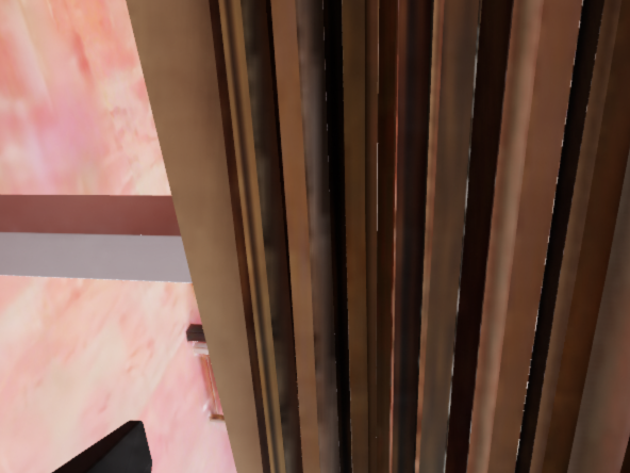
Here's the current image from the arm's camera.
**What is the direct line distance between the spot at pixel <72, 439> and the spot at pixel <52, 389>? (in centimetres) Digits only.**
16.4

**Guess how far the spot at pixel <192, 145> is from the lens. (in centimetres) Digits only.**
10.4

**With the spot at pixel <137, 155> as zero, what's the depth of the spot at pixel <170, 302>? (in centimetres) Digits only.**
23.4

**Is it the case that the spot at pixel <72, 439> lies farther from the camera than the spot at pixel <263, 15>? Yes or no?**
yes

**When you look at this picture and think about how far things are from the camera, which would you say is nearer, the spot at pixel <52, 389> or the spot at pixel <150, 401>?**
spot at pixel <52, 389>

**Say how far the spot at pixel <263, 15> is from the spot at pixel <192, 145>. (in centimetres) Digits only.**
4.4

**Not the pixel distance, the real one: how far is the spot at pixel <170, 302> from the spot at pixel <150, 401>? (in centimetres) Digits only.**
32.9

